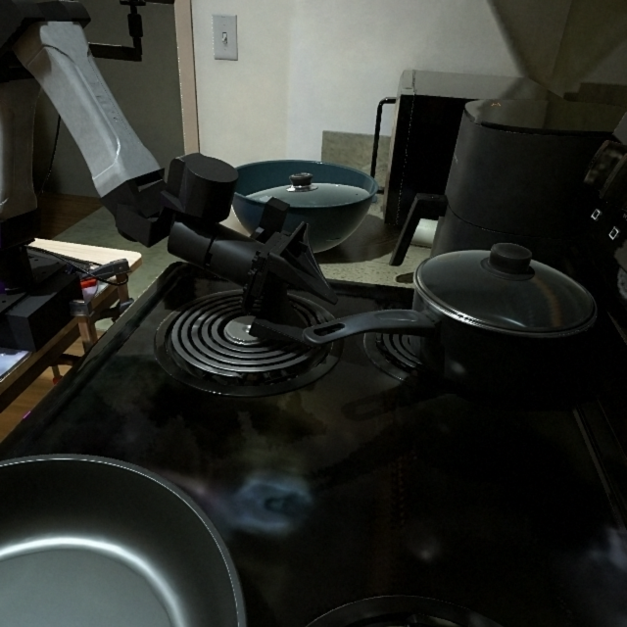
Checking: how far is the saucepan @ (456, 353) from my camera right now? Around 535 millimeters
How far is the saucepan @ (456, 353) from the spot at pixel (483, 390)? Around 49 millimeters
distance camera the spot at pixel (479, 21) Around 1318 millimeters
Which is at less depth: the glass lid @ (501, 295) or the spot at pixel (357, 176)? The glass lid @ (501, 295)
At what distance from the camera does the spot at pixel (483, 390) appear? Around 539 millimeters
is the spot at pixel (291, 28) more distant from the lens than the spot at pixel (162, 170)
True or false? True
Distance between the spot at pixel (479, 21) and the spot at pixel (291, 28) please Around 489 millimeters
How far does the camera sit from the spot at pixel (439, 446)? Around 501 millimeters
